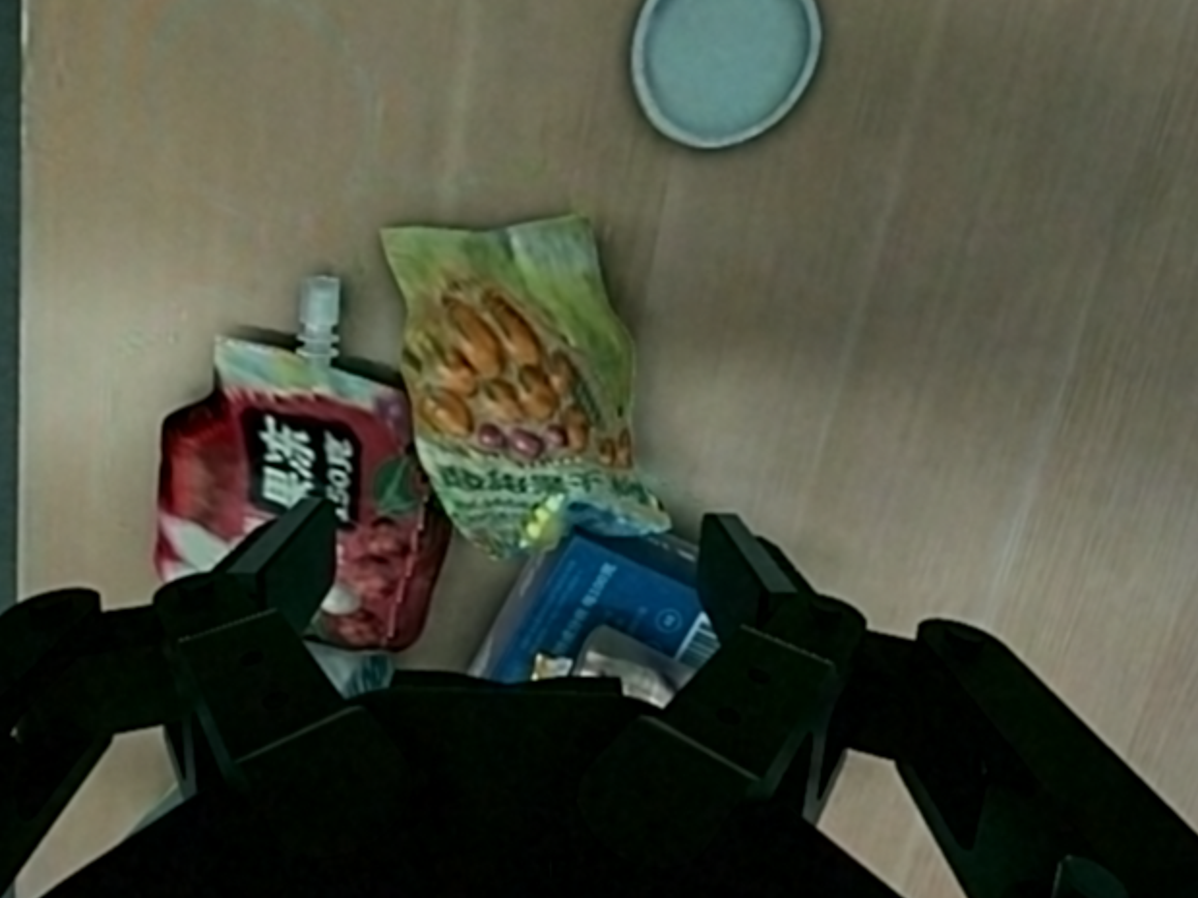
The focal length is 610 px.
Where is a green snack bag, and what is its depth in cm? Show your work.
Location: (477, 341)
Edges: (492, 230), (555, 545)
Span in pixels = sqrt((555 - 492)^2 + (545 - 230)^2) = 321 px
Physical span: about 12.8 cm
Depth = focal length * physical span / span in pixels = 610 * 12.8 / 321 = 24.3 cm
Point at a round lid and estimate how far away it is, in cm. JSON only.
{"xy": [703, 47], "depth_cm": 23.8}
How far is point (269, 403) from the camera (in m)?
0.243
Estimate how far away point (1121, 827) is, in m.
0.061
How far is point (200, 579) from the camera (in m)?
0.097
